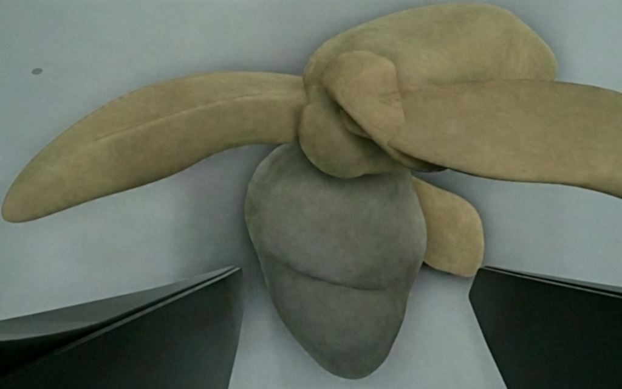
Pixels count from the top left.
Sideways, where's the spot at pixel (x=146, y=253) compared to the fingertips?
63 mm left
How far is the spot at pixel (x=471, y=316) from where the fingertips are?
Approximately 53 mm
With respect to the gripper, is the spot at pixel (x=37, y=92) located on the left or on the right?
Left
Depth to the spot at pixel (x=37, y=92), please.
Approximately 116 mm
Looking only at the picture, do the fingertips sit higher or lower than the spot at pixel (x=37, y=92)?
Lower
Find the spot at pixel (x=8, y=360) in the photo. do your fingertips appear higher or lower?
Higher
